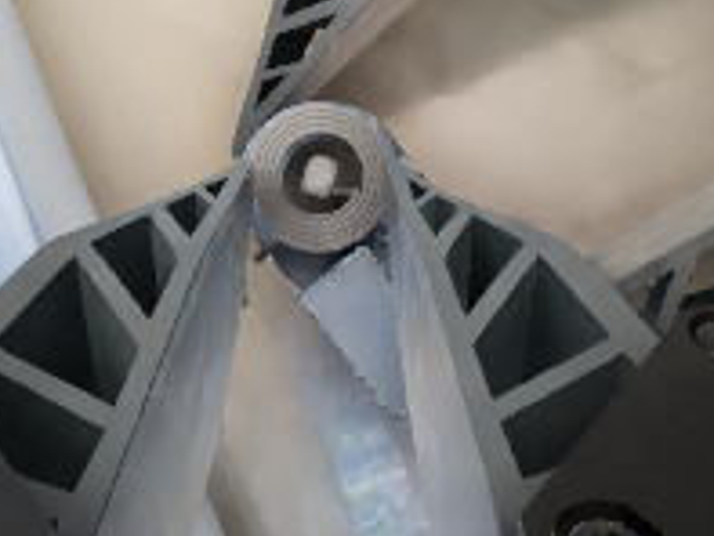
**Next, the distance between the grey spiral spring at [295, 190] and pixel [599, 454]. [m] No need to be exact. Just the number.**
0.08

**Please identify which of the grey spiral spring at [295, 190] and pixel [599, 454] is nearest the camera.**
pixel [599, 454]

**Of pixel [690, 436] and pixel [12, 157], which one is farther from the camera?**
pixel [12, 157]

**Work out how far pixel [16, 211] is from the camera's viewpoint. [m] No need to be exact. Just the number.**
0.11

**does pixel [19, 371] sit closer to the lens than pixel [12, 201] does**
Yes

